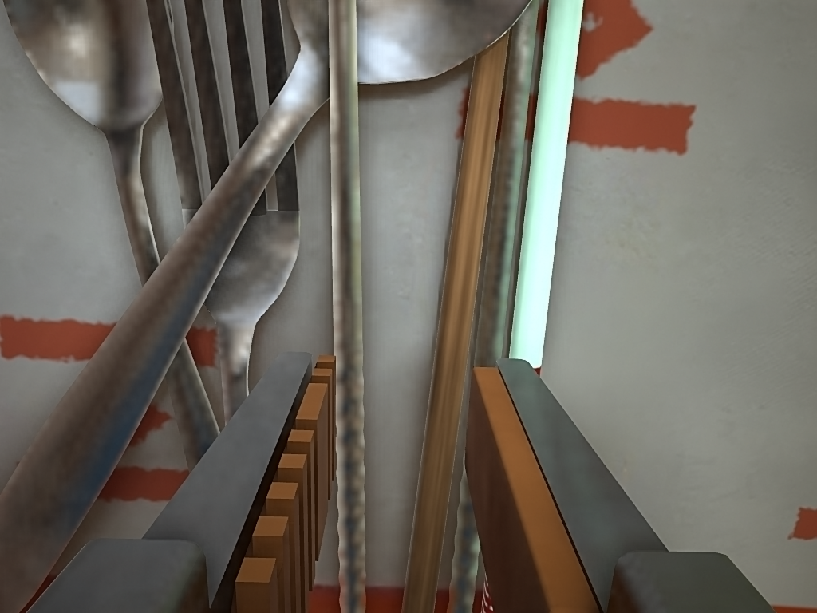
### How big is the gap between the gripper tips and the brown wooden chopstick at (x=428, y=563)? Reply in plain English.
63 millimeters.

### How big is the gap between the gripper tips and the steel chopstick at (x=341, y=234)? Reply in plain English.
35 millimeters.

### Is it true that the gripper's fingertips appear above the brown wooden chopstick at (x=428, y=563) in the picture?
Yes.

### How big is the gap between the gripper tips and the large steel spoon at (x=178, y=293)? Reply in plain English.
47 millimeters.

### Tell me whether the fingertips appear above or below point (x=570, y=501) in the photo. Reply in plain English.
In the photo, the fingertips are above point (x=570, y=501).

